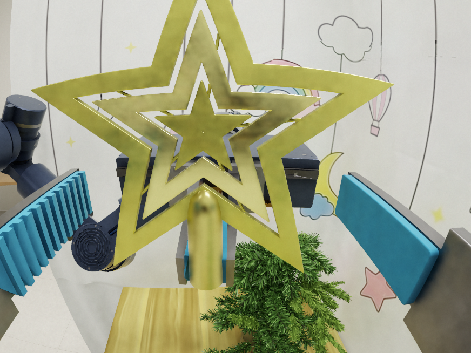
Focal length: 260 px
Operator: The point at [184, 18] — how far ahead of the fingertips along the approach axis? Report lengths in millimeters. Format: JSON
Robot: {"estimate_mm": 10}
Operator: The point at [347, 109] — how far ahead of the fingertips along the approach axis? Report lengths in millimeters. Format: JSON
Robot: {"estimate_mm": 8}
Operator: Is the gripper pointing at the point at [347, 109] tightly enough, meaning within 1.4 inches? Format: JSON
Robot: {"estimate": false}
